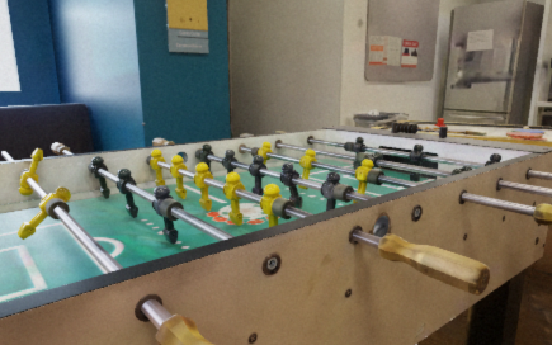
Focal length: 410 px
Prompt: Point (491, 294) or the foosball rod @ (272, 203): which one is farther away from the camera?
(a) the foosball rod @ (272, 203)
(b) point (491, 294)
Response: (b)

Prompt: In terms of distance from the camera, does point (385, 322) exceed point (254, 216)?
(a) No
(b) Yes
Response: (a)

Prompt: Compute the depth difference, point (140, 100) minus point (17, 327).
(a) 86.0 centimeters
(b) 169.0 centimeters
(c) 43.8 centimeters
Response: (b)

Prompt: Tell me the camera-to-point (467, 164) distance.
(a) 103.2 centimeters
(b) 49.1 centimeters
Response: (a)

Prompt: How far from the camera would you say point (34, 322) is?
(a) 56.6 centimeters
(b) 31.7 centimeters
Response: (b)

